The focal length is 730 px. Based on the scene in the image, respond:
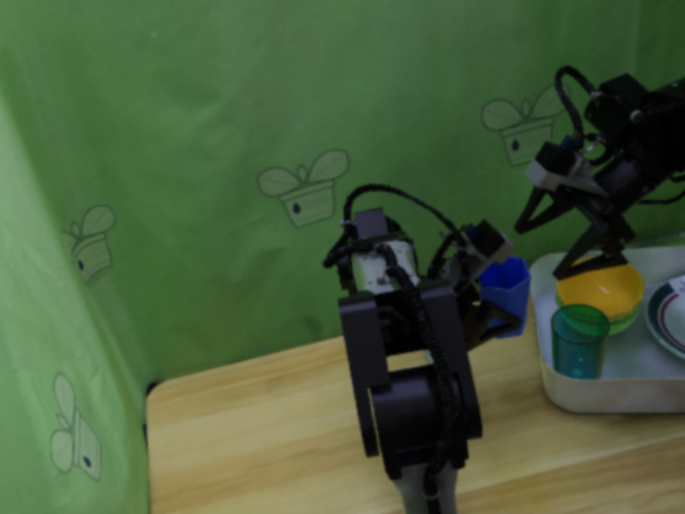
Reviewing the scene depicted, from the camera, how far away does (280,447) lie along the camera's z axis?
103.3 cm

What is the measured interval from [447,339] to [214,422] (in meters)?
0.622

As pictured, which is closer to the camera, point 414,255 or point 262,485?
point 414,255

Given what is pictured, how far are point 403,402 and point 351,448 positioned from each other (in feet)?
1.607

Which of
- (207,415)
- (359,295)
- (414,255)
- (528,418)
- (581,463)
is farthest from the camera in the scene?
(207,415)

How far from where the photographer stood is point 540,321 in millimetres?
1134

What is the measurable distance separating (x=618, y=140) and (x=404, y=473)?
50.6 cm

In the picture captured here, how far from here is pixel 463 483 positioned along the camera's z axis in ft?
3.108

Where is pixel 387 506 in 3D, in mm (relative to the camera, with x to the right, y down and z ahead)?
(57, 319, 938)

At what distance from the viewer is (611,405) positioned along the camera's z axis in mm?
977

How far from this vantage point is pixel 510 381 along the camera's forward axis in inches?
41.71

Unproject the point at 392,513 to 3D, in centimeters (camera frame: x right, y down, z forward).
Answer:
(6.3, 32.5, 93.0)

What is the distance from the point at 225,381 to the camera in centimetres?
114.4

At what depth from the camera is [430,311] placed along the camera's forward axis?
0.562 metres

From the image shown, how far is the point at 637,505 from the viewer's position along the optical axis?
0.891 m

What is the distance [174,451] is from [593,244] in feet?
2.121

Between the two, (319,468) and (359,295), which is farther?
(319,468)
